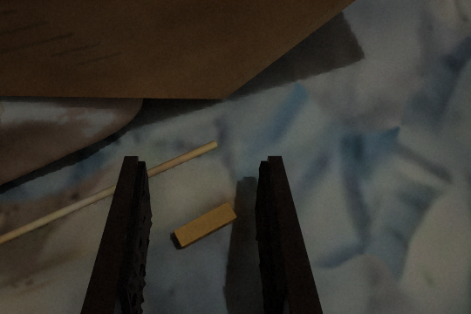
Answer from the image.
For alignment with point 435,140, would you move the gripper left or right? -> Right.
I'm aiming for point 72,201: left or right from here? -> Left.
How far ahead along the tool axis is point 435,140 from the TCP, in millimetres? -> ~27mm.
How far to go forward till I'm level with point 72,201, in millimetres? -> ~9mm.
